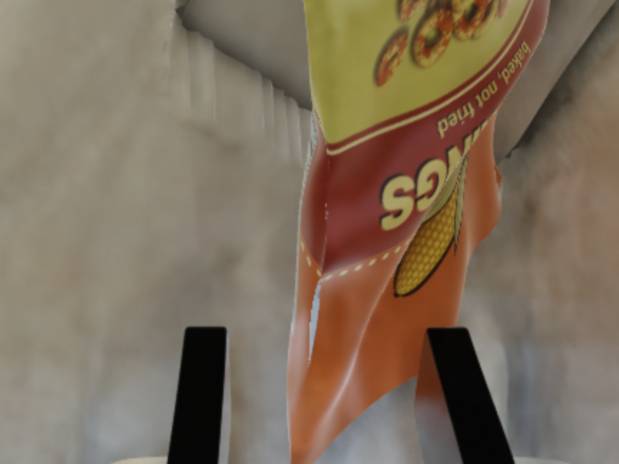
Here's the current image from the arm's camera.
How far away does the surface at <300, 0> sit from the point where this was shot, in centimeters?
22.6 centimeters.
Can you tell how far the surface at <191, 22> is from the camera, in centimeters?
About 23.3 centimeters from the camera.
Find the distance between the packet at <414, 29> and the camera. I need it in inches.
Looks like 5.0 inches.
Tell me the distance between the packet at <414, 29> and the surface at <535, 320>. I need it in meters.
Looks like 0.110 meters.
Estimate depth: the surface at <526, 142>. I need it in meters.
I'd say 0.236 meters.
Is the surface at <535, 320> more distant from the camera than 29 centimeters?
No
